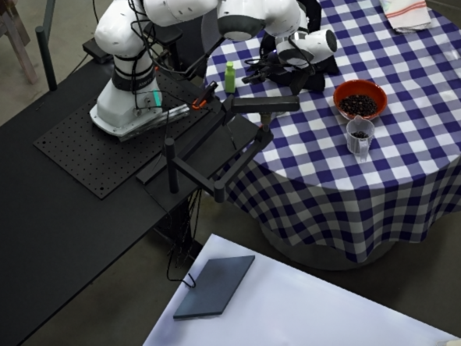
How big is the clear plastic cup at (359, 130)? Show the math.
Real size ≈ 11.0 cm
Endpoints: (353, 153), (363, 118)
Size in the image = √((363 - 353)² + (153 - 118)²) = 36 px
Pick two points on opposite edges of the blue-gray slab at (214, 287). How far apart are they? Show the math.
Real size ≈ 11.2 cm
Endpoints: (197, 276), (231, 298)
Size in the image = √((231 - 197)² + (298 - 276)²) = 40 px
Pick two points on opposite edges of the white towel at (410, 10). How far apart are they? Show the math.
Real size ≈ 14.0 cm
Endpoints: (386, 17), (426, 7)
Size in the image = √((426 - 386)² + (17 - 7)²) = 41 px
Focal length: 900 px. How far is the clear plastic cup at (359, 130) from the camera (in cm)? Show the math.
Depth = focal length · real size / size in the image = 900 · 11.0 / 36 = 275.0 cm
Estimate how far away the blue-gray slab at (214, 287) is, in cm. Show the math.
Depth = focal length · real size / size in the image = 900 · 11.2 / 40 = 252.0 cm
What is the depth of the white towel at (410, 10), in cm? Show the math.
Depth = focal length · real size / size in the image = 900 · 14.0 / 41 = 307.3 cm
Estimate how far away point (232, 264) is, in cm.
248.0
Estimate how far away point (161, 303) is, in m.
3.284
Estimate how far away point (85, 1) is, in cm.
444.0
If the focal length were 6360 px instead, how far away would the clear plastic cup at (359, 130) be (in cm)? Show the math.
Depth = focal length · real size / size in the image = 6360 · 11.0 / 36 = 1943.3 cm
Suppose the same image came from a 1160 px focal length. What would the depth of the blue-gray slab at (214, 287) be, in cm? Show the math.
Depth = focal length · real size / size in the image = 1160 · 11.2 / 40 = 324.8 cm
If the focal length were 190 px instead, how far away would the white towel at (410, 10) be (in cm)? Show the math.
Depth = focal length · real size / size in the image = 190 · 14.0 / 41 = 64.9 cm
